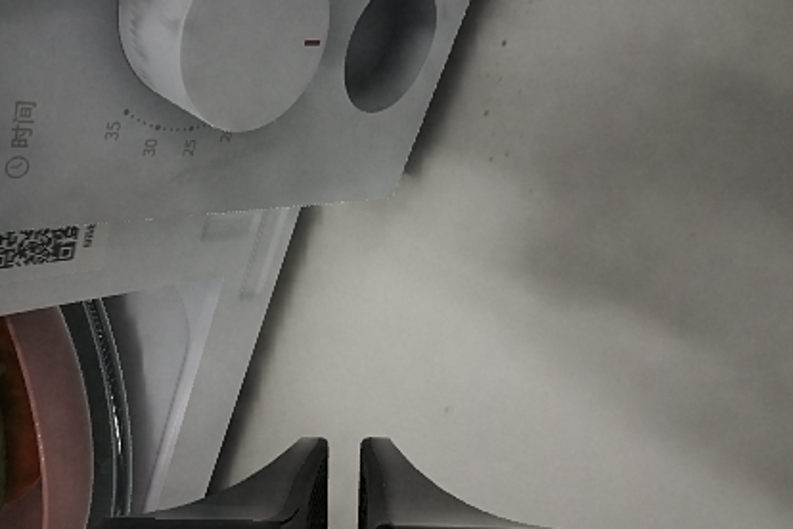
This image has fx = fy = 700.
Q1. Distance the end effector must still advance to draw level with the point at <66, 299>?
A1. Approx. 58 millimetres.

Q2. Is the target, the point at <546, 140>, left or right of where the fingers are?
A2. Right.

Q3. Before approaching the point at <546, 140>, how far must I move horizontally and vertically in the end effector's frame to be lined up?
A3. 60 millimetres right, then 73 millimetres up.

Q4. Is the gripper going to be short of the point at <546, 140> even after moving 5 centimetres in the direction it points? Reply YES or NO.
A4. YES.

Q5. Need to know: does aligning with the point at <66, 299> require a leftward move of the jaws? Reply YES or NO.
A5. YES.

